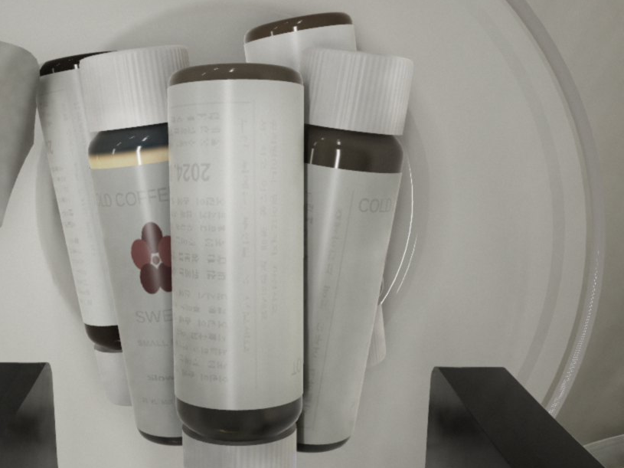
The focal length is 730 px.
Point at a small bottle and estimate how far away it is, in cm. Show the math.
Position in the image: (237, 114)
Edge pixels: (172, 289), (303, 289)
Size in pixels = 303 - 172 = 131 px
Actual size ≈ 2.3 cm
Distance = focal length × actual size / size in pixels = 730 × 2.3 / 131 = 12.8 cm
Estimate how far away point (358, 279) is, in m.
0.138
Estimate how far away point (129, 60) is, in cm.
13.1
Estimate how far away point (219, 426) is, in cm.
12.6
